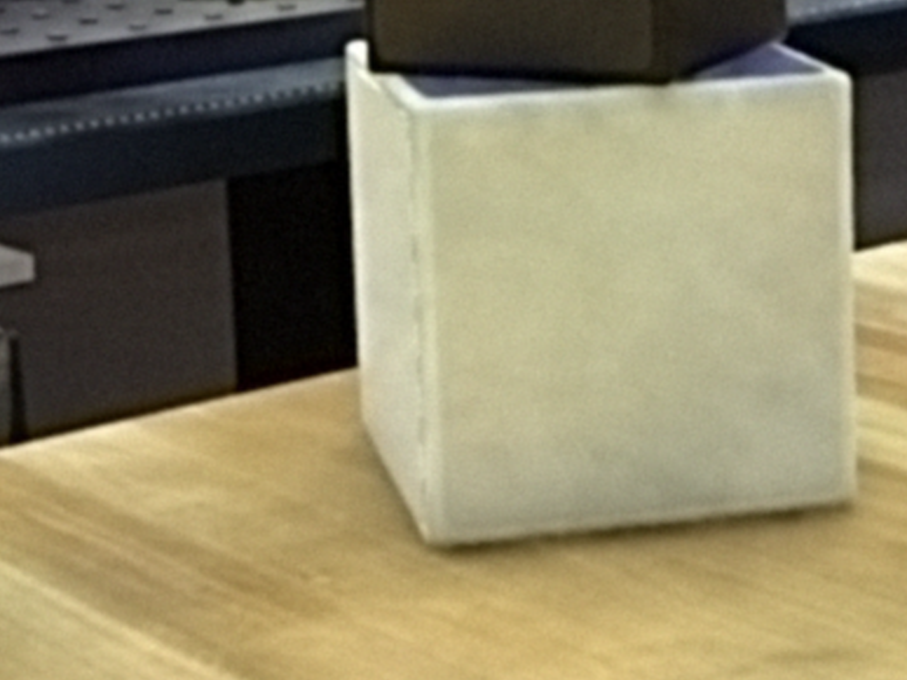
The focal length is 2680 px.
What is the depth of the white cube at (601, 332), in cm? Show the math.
Actual size ≈ 7.1 cm
Opposite edges: (598, 84), (605, 529)
Apparent size = sqrt((605 - 598)^2 + (529 - 84)^2) = 445 px
Depth = focal length * actual size / apparent size = 2680 * 7.1 / 445 = 42.8 cm
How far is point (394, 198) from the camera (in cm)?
43.0
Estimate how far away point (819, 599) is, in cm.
39.3
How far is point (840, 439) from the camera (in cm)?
43.2
